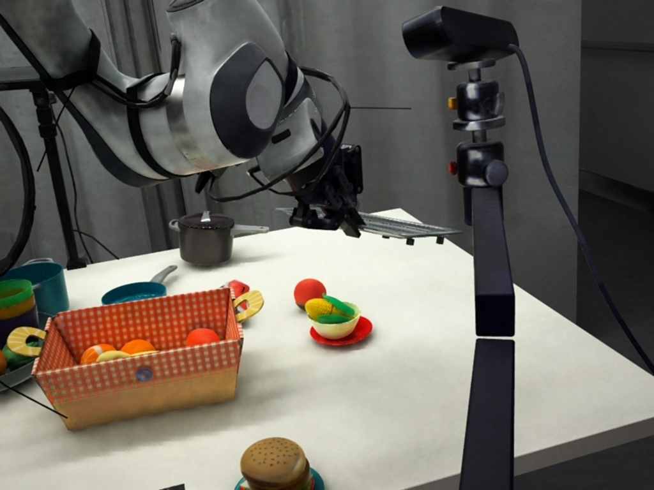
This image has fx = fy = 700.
Depth of the red checkered box at (x=206, y=382) from the viewer? Round it. Answer in a sentence. -> The depth of the red checkered box at (x=206, y=382) is 0.91 meters.
distance camera the spot at pixel (x=569, y=391)
Round it. Answer in a sentence. -> The spot at pixel (x=569, y=391) is at a depth of 0.89 meters.
Please tell me whether the toy hamburger at (x=283, y=456) or the black pot at (x=209, y=252) is farther from the camera. Answer in a sentence. -> Of the two, the toy hamburger at (x=283, y=456) and the black pot at (x=209, y=252), the farther is the black pot.
